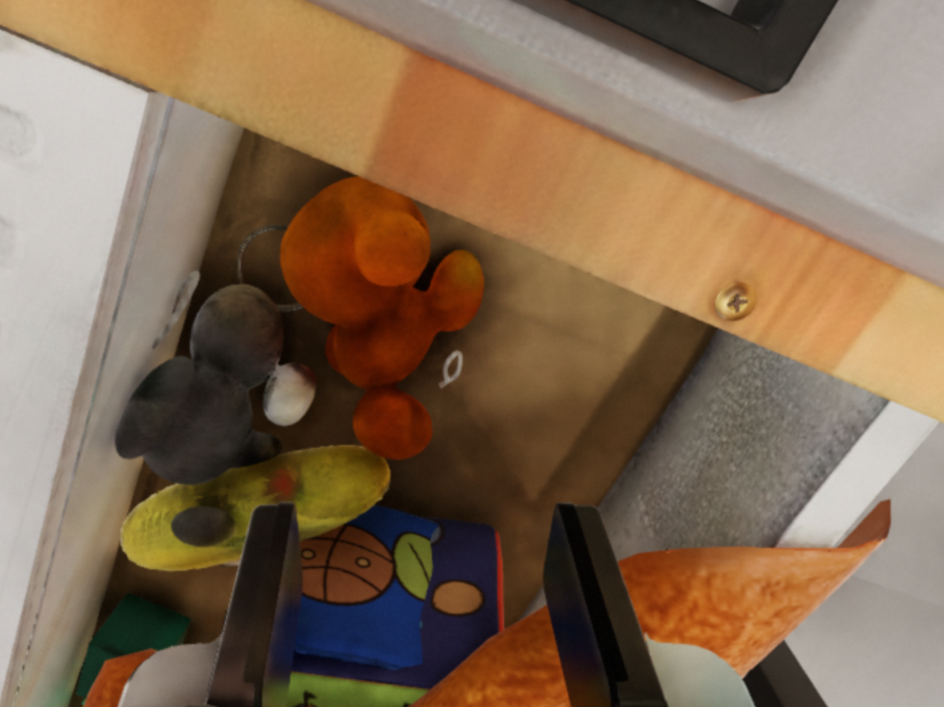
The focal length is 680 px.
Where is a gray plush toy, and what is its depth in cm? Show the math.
Location: (190, 441)
Edges: (163, 477), (283, 326)
Size in the image = √((283 − 163)² + (477 − 326)²) = 193 px
Physical size ≈ 5.5 cm
Distance = focal length × physical size ÷ size in the image = 680 × 5.5 ÷ 193 = 19.4 cm
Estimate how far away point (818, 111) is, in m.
0.091
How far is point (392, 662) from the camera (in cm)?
17.8
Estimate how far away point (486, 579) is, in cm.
21.1
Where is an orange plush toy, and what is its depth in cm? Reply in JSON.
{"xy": [373, 310], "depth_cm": 18.1}
